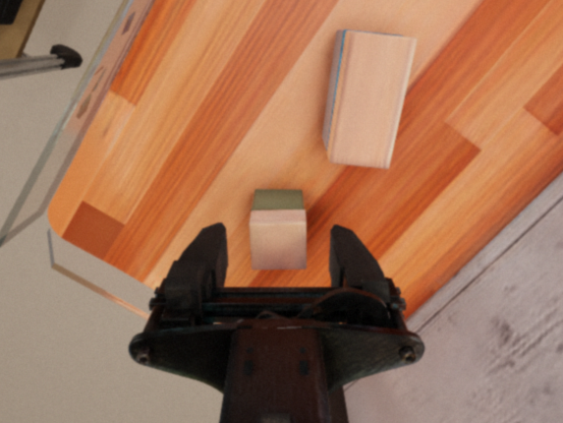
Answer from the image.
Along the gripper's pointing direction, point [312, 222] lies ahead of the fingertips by 47 mm.
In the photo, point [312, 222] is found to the right of the gripper.
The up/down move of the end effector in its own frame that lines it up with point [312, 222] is 14 mm down.
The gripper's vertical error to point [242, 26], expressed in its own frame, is 104 mm up.
